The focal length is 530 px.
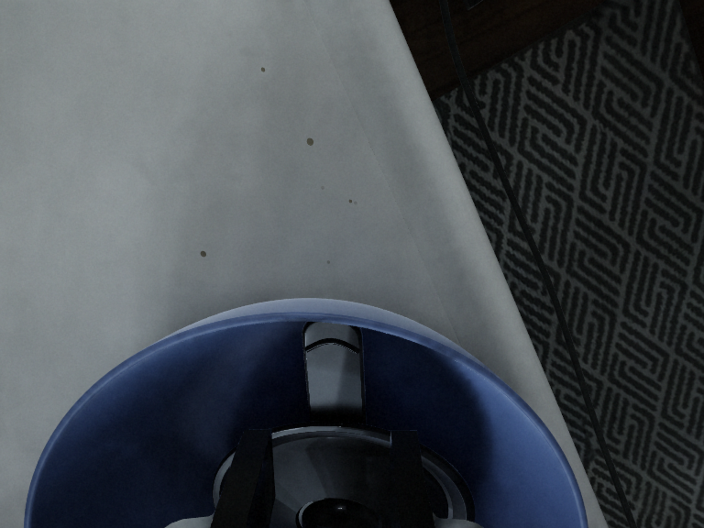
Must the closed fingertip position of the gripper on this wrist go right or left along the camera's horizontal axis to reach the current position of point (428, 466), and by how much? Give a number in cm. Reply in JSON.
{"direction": "right", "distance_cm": 3.3}

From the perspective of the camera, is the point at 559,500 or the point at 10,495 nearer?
the point at 559,500

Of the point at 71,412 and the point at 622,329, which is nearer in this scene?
the point at 71,412

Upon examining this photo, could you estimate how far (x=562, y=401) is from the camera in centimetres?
122.5

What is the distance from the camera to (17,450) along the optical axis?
22.5cm

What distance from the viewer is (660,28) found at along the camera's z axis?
1.00m

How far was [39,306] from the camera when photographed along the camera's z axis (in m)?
0.21

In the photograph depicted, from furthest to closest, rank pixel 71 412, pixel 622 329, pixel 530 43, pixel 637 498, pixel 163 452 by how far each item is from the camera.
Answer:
pixel 637 498
pixel 622 329
pixel 530 43
pixel 163 452
pixel 71 412

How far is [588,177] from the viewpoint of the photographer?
3.548 feet

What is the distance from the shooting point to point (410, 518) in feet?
0.34

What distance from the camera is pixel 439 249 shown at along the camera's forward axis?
19.8cm

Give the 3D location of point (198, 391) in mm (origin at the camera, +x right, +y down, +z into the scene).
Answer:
(-60, 50, 208)

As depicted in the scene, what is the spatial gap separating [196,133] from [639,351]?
1245 millimetres

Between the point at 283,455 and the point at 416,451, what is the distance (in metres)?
0.08

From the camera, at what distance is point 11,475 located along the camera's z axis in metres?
0.23

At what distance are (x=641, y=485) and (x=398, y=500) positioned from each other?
145.1 cm

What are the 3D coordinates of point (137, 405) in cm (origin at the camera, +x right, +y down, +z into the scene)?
(-7.7, 5.1, 19.1)

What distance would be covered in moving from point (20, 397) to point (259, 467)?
0.15m

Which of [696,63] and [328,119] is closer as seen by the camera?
[328,119]

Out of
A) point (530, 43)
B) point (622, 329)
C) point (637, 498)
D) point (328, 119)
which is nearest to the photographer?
point (328, 119)

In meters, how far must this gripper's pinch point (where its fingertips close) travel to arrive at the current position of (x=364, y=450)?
0.05

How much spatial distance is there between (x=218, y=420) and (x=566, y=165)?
1026 millimetres

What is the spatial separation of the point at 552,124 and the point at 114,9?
101.7 centimetres

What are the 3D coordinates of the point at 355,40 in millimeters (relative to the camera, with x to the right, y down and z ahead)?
(1, -75, 177)

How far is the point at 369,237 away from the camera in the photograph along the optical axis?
19.7 centimetres

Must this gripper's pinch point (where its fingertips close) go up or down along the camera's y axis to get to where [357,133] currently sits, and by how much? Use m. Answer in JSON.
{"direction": "up", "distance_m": 0.097}

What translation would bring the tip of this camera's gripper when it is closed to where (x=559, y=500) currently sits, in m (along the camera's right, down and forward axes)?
(0.071, 0.024, 0.029)
